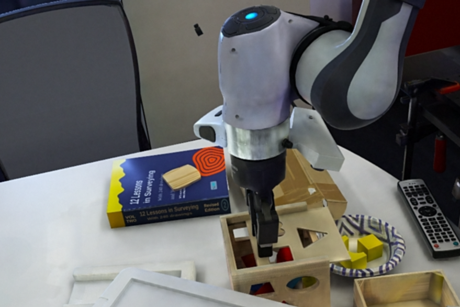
* **camera-to-remote control distance (m):** 1.076
* **breadth of the remote control (m):** 0.055
